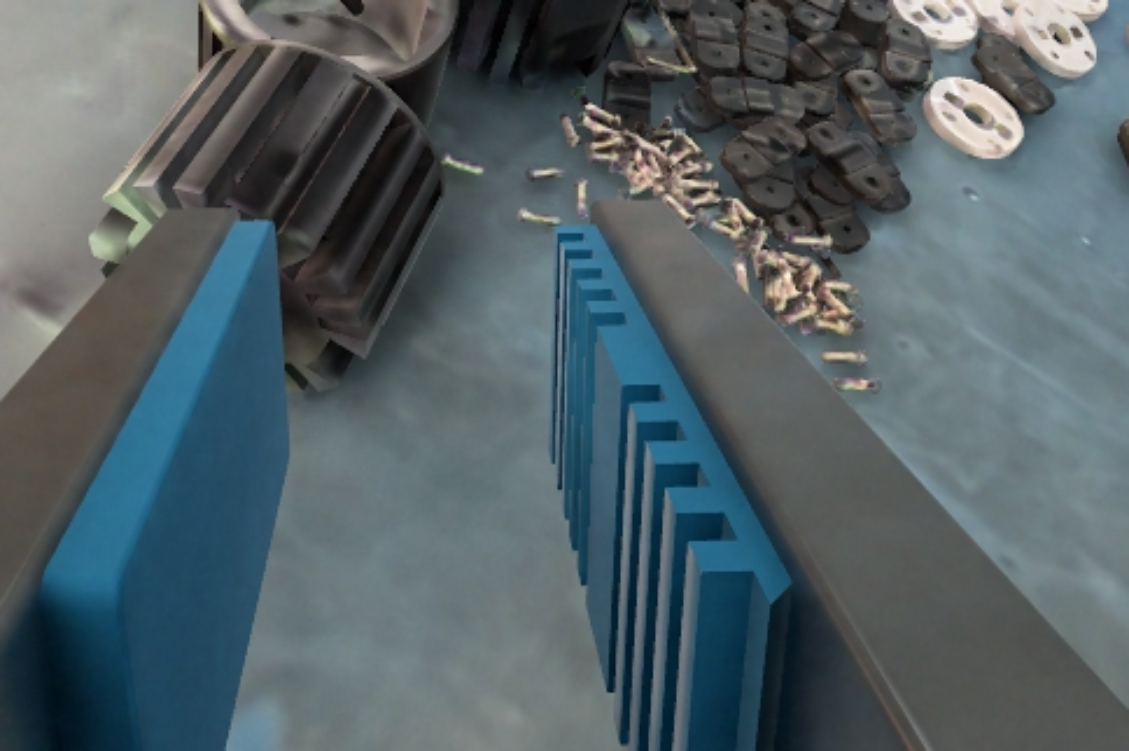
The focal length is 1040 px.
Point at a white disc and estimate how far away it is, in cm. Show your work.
Location: (966, 94)
Opposite edges: (928, 88), (1017, 147)
Apparent span = sqrt((1017 - 928)^2 + (147 - 88)^2) = 107 px
Real span ≈ 2.6 cm
Distance from the camera = focal length * real span / apparent span = 1040 * 2.6 / 107 = 25.3 cm
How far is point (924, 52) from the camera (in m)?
0.270
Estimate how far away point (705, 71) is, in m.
0.256
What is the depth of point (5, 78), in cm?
22.3
